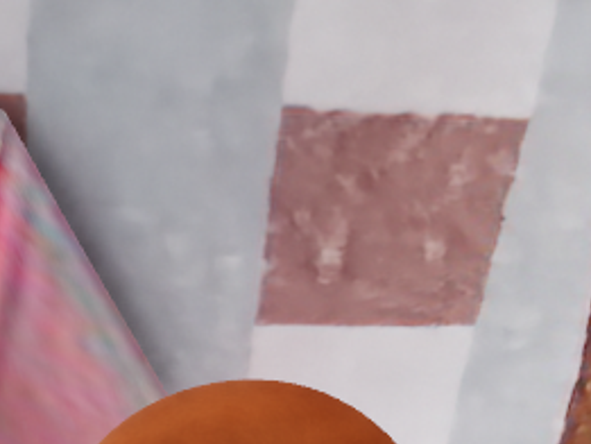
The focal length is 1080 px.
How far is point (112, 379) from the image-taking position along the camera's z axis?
10.53 inches

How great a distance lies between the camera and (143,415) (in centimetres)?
11.5

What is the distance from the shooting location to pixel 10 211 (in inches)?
9.38

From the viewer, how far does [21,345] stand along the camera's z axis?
8.44 inches

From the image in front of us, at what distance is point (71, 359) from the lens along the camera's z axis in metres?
0.243

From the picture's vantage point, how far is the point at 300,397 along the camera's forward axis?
0.116 meters

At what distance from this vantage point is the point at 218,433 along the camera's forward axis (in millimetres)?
108

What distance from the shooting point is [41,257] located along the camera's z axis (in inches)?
9.80
